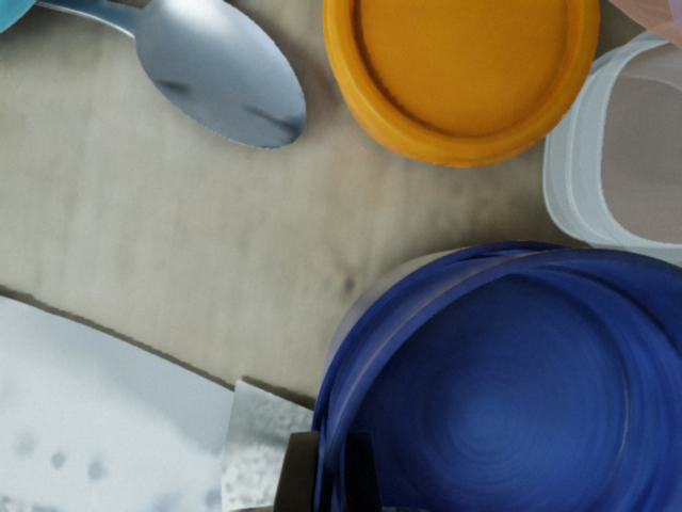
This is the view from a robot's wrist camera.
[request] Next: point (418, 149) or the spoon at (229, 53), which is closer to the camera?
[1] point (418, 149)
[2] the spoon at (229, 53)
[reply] [1]
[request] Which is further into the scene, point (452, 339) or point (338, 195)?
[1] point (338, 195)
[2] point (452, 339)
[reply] [1]
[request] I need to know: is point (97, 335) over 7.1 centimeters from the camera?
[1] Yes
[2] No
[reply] [1]
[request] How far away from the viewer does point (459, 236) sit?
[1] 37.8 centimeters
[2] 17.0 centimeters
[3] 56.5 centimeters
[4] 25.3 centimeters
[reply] [2]
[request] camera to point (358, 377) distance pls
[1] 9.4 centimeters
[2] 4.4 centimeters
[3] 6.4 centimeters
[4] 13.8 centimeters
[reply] [1]
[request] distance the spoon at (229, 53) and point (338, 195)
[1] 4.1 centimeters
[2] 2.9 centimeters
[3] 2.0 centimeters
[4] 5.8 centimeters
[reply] [4]
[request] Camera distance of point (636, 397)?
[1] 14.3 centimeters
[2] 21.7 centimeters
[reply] [1]
